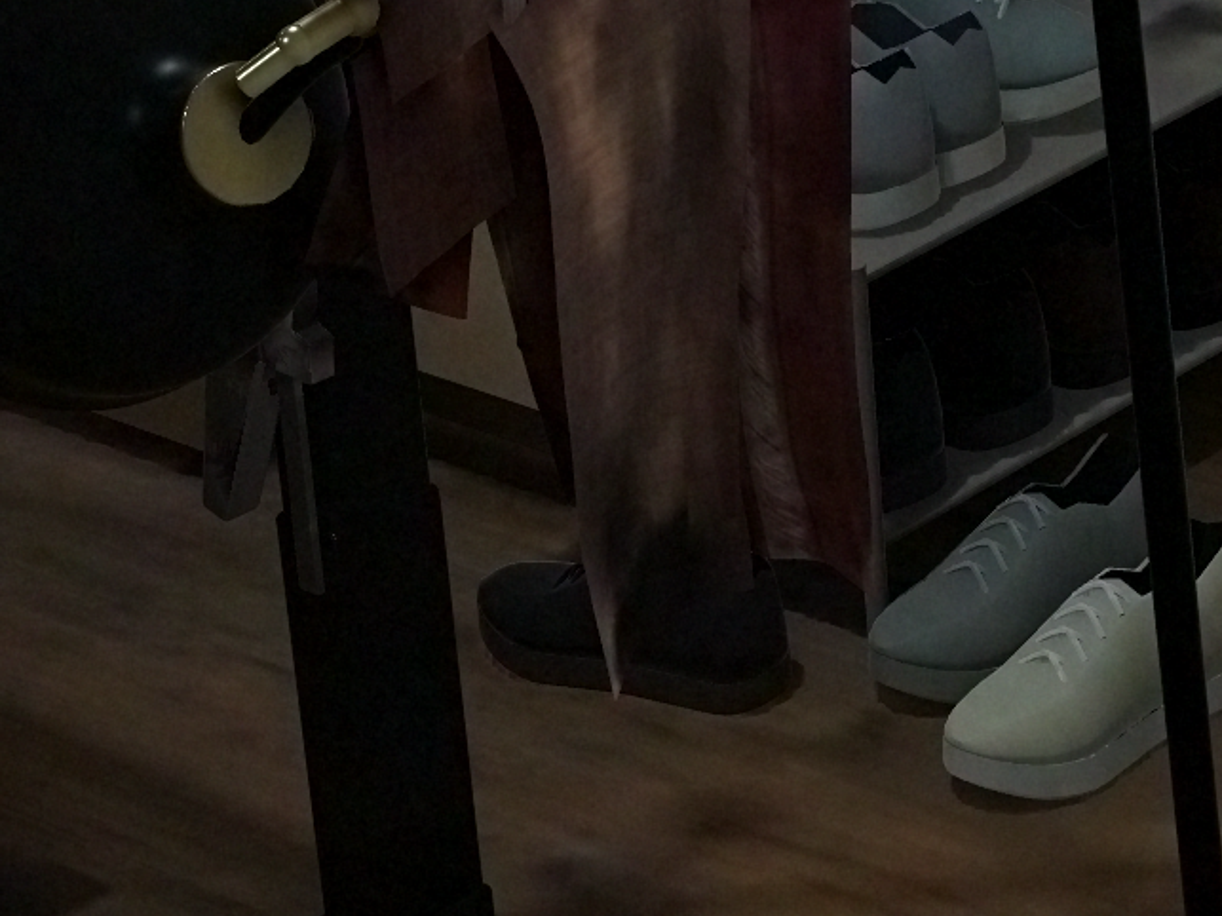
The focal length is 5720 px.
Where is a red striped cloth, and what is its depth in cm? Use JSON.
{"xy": [631, 240], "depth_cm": 217.4}
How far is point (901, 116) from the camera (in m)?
3.849
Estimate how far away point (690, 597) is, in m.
2.268
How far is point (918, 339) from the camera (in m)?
3.924
